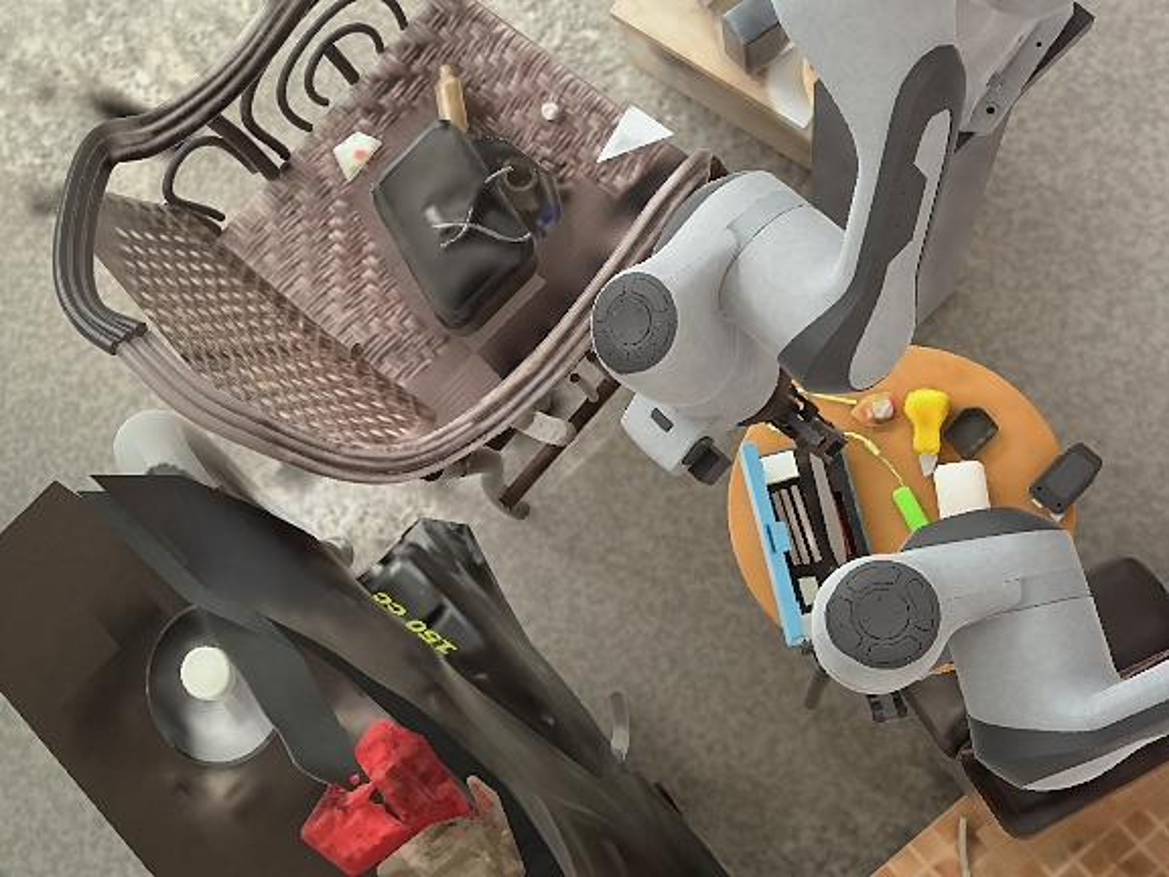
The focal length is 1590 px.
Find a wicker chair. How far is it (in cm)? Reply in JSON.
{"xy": [240, 301], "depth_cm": 193.2}
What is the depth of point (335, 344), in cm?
196.8
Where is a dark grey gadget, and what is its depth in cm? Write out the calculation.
Pixel: (1052, 486)
Edge pixels: (1041, 507), (1091, 449)
Apparent size = sqrt((1091 - 1041)^2 + (507 - 449)^2) = 77 px
Actual size ≈ 6.9 cm
Depth = focal length * actual size / apparent size = 1590 * 6.9 / 77 = 142.5 cm
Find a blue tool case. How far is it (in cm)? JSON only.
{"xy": [774, 538], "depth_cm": 140.0}
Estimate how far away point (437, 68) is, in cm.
213.1
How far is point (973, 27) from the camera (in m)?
1.348
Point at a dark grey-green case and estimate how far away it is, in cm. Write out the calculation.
Pixel: (473, 291)
Edge pixels: (399, 152), (527, 280)
Apparent size = sqrt((527 - 399)^2 + (280 - 152)^2) = 181 px
Actual size ≈ 23.2 cm
Depth = focal length * actual size / apparent size = 1590 * 23.2 / 181 = 203.8 cm
